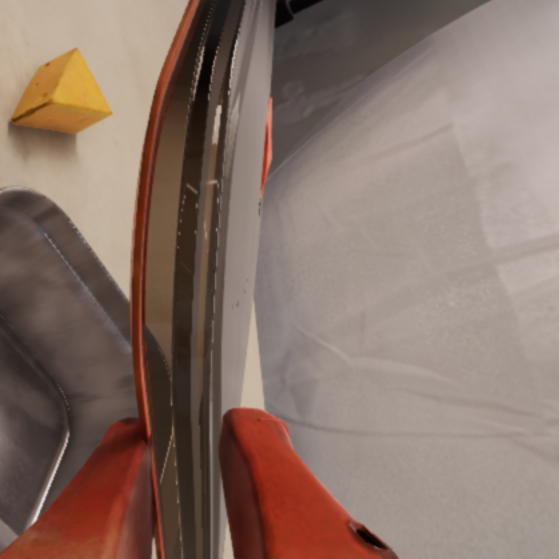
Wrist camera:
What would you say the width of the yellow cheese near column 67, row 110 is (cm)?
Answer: about 4.7 centimeters
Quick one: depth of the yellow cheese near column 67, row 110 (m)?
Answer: about 0.408 meters
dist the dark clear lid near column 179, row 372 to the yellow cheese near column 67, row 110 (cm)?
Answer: about 34.8 centimeters
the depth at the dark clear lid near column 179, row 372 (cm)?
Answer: about 8.8 centimeters
